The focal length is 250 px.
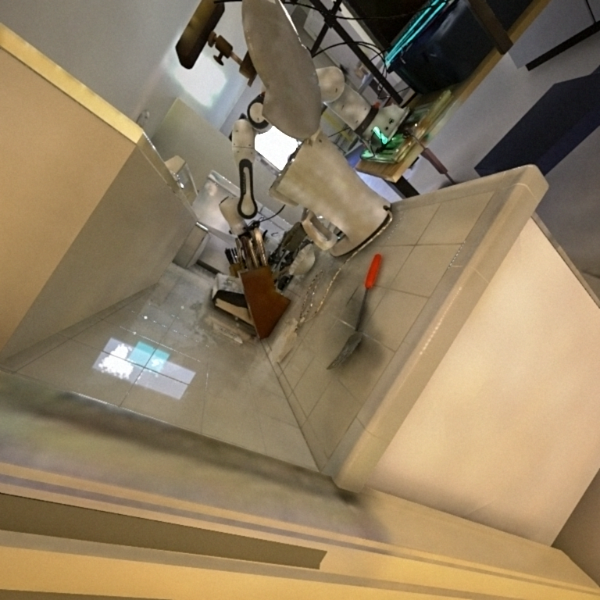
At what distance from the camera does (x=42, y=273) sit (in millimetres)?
263

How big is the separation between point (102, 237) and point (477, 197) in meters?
0.616

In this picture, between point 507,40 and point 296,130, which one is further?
point 507,40

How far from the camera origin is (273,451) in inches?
16.23

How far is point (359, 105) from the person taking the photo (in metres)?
1.076

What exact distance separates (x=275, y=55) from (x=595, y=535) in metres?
1.437

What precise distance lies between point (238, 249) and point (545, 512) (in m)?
1.223

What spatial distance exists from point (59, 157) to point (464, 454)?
0.821 metres

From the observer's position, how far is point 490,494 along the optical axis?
1.967ft

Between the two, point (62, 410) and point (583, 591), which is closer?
point (62, 410)

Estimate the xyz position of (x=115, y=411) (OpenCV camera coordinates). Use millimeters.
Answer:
(-212, 127, 283)

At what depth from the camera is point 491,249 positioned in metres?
0.397

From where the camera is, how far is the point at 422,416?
47.6 cm

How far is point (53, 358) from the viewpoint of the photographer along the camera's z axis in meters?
0.326

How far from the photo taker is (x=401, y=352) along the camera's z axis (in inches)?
16.59

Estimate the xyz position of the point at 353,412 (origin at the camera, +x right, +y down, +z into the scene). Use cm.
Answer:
(9.5, 20.1, 44.1)

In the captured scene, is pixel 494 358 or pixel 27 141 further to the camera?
pixel 494 358
